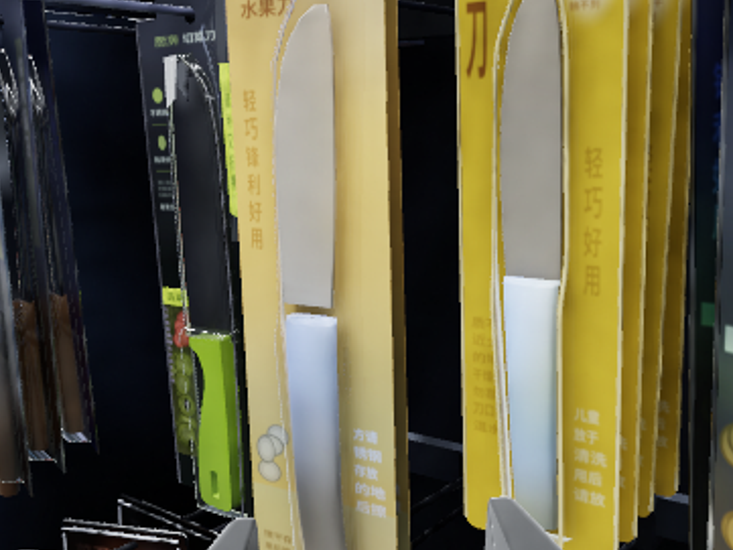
Of pixel (427,311) and the hanging yellow knife packet @ (331,429), the lower depth value goes to the hanging yellow knife packet @ (331,429).
Measured in 3D, the distance from the hanging yellow knife packet @ (331,429) to pixel (250,70) is 15.0 centimetres.
From the lens, pixel (155,315) is about 73.2 centimetres away.
Looking through the camera, pixel (250,70) is about 36.4 centimetres away.
